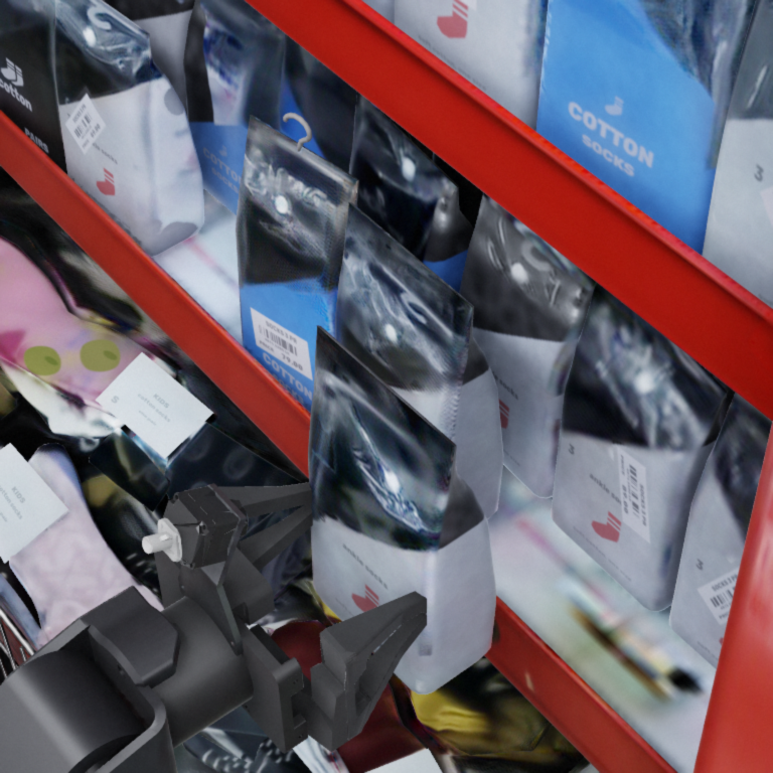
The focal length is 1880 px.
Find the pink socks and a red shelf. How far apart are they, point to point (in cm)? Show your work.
Pink socks: pixel (53, 334), depth ~ 152.3 cm
Red shelf: pixel (651, 280), depth ~ 76.2 cm
Offset in the image plane ~ 37.6 cm
Depth offset = 152.3 - 76.2 = 76.1 cm
Distance = sqrt(offset in the image plane**2 + depth offset**2) = sqrt(37.6**2 + 76.1**2) = 84.9 cm
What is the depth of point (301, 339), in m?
1.10
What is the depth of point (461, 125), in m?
0.82
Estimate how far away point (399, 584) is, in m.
0.90
